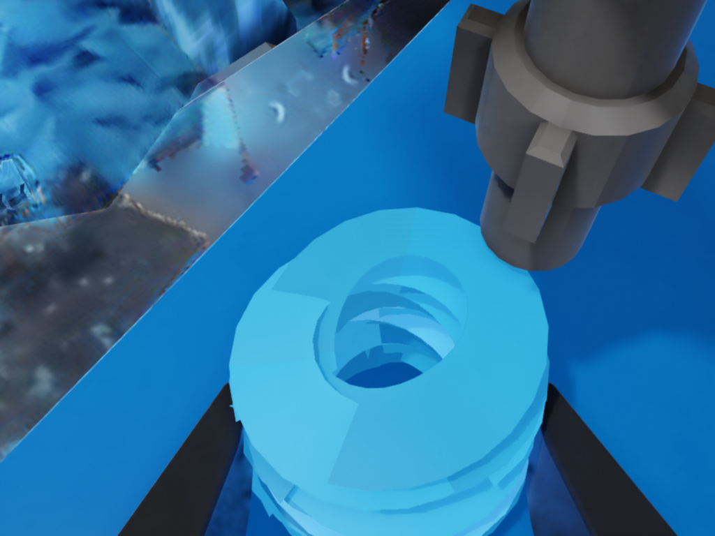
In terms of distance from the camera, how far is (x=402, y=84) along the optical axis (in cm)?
18.4

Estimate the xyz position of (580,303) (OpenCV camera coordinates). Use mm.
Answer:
(43, 7, 157)

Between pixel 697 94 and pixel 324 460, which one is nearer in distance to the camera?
pixel 697 94

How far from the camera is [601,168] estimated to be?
0.281 feet

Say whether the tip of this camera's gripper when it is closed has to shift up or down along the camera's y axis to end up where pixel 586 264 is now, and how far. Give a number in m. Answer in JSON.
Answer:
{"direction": "up", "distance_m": 0.023}

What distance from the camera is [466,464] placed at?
104 mm

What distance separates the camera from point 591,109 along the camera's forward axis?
0.080 metres

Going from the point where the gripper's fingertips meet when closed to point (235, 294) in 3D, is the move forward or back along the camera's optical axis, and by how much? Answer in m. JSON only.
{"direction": "forward", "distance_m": 0.023}

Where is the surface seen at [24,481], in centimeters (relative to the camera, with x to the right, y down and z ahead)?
(-5.7, 3.7, 13.9)

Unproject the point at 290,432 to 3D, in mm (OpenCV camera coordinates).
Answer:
(-9, 22, 107)

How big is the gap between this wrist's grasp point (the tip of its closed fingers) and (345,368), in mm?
12

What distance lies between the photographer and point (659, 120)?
0.267 feet

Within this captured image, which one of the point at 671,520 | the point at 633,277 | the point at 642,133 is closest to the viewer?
the point at 642,133

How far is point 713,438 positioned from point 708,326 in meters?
0.022

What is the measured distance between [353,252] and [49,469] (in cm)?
6.9

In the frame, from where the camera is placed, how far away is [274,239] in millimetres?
163

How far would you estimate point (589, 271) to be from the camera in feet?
0.526

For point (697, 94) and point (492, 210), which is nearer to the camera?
point (697, 94)

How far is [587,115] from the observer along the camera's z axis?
3.17 inches

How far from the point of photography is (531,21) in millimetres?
81

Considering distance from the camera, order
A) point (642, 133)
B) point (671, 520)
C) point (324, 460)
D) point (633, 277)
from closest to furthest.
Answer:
point (642, 133), point (324, 460), point (671, 520), point (633, 277)

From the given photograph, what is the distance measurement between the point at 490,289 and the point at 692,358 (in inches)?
2.48

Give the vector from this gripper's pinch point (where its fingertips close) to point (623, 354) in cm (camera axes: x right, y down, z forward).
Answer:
(4.6, -0.6, 1.8)

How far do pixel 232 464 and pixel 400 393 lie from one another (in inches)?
1.07

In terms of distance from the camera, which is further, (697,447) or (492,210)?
(697,447)

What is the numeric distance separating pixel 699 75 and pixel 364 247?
114 millimetres
